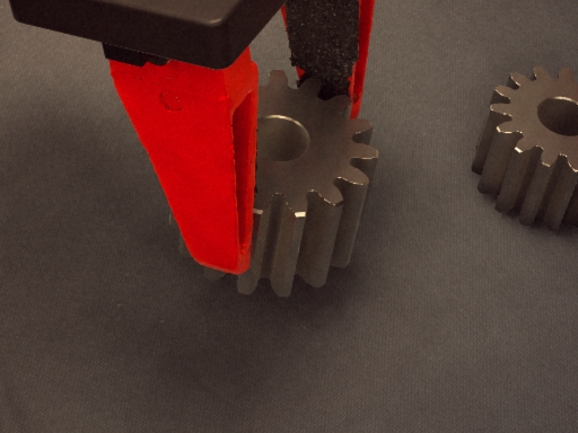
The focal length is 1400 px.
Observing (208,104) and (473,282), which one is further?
(473,282)

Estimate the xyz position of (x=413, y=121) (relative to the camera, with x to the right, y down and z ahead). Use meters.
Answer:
(0.038, -0.029, 0.422)

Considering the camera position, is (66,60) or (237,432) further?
(66,60)

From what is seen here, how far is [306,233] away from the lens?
0.349 metres

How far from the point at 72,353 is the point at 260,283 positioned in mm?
54

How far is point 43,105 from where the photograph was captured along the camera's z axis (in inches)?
16.08

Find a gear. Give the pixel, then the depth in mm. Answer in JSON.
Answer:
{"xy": [522, 140], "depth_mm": 385}

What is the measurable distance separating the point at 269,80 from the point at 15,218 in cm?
8.0

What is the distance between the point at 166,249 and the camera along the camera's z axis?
378mm

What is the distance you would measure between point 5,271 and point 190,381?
0.059 m

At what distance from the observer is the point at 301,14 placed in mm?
351

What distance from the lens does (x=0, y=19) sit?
16.95 inches

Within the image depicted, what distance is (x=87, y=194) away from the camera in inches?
15.26

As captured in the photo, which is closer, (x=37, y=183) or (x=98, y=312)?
(x=98, y=312)

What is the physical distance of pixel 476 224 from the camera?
397mm

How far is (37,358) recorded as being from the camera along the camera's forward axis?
0.350 m

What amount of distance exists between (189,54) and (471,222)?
156 millimetres

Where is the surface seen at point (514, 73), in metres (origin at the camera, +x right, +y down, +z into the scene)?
(0.065, -0.041, 0.403)
